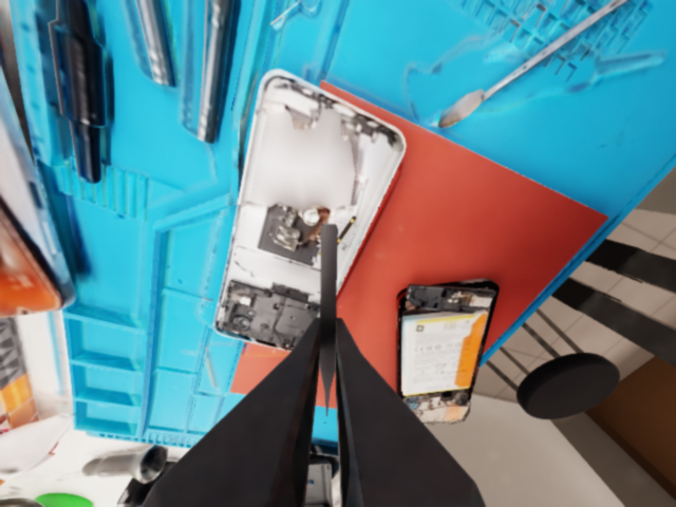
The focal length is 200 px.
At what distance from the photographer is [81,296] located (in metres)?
0.147

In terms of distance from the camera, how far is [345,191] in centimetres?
11.7

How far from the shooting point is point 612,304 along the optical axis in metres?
0.367

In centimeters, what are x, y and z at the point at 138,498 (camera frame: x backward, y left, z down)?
(-21.8, 21.4, 26.3)

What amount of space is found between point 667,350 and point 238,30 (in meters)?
0.629

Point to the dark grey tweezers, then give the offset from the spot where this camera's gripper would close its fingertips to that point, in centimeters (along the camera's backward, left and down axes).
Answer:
[329,331], offset (0.6, -0.1, 0.0)

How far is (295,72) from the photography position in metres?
0.101

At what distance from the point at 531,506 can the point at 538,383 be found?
895 millimetres

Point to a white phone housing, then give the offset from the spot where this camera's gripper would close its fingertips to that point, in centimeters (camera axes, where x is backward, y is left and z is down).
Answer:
[303, 131], offset (0.3, 1.2, -10.1)

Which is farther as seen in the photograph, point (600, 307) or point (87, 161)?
point (600, 307)

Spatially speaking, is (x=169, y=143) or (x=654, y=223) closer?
(x=169, y=143)

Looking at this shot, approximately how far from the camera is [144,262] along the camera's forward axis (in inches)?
5.45

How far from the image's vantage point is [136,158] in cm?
11.3

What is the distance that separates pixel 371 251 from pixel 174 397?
0.239 meters

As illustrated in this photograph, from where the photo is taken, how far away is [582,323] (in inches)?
50.39

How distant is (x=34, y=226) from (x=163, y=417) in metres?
0.211

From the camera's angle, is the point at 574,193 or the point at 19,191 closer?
the point at 19,191

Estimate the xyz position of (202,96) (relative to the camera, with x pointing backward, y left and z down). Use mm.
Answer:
(-96, 64, -74)

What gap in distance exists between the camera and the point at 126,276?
0.142m
